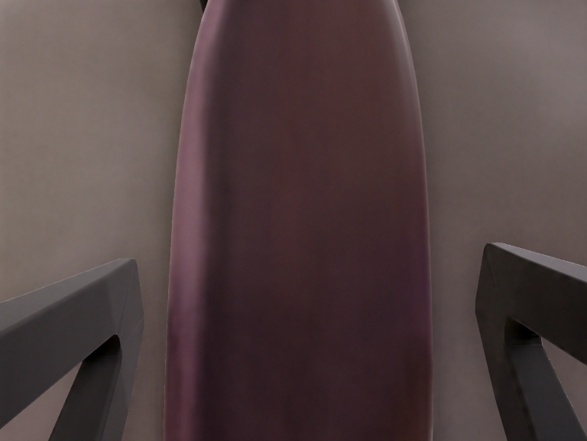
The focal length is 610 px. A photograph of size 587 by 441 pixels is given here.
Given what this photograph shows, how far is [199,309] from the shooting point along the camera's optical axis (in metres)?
0.11

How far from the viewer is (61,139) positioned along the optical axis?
159mm

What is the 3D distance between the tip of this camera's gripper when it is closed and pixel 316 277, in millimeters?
1

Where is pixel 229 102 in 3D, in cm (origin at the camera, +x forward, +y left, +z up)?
(11.7, 1.2, 2.3)

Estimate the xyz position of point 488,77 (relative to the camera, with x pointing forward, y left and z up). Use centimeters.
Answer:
(16.3, -5.2, 3.8)

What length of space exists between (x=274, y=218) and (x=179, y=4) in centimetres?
8.4

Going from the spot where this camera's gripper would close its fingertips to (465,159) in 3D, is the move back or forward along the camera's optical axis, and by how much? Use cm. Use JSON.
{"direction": "forward", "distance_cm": 4.9}

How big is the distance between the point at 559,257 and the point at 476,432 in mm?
48

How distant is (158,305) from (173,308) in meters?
0.04

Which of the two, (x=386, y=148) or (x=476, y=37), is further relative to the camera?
(x=476, y=37)

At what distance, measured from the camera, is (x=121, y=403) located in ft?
0.32

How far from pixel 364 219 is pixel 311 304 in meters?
0.02

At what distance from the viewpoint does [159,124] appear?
0.16 m

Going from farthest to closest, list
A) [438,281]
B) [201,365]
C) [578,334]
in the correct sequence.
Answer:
[438,281]
[201,365]
[578,334]

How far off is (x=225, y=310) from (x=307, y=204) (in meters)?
0.02

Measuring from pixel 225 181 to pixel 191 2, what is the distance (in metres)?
0.07

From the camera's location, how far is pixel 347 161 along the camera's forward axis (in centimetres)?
11.4

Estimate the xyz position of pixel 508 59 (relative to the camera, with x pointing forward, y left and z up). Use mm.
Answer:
(164, -58, 43)

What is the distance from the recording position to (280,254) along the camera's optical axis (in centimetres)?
11.1

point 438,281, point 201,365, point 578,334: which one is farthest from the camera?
point 438,281

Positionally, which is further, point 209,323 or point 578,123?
point 578,123

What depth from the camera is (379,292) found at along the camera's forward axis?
11.0cm

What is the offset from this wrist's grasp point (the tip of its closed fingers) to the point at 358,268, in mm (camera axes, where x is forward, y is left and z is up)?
(1, -9, 2)

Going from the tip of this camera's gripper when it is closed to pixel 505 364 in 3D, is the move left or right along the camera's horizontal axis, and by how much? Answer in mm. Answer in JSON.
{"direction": "right", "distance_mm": 30}

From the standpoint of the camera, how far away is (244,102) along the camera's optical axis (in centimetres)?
11.7

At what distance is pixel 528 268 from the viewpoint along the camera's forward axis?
86 mm

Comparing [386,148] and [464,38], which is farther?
[464,38]
